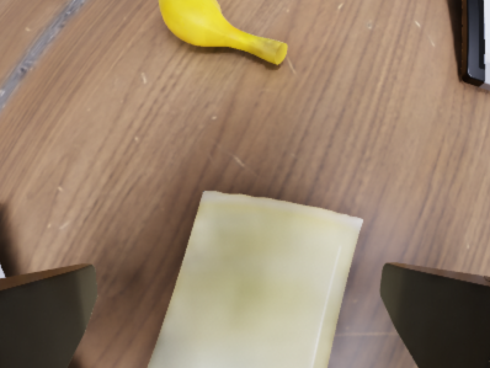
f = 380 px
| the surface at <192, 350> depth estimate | 0.151 m. |
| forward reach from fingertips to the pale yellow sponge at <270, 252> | 0.050 m. |
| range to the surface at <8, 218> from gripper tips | 0.167 m. |
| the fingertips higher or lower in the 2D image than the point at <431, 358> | Higher. |
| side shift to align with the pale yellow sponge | 0.015 m to the right. |
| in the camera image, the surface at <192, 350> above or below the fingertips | Below. |
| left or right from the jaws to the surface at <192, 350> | Left. |
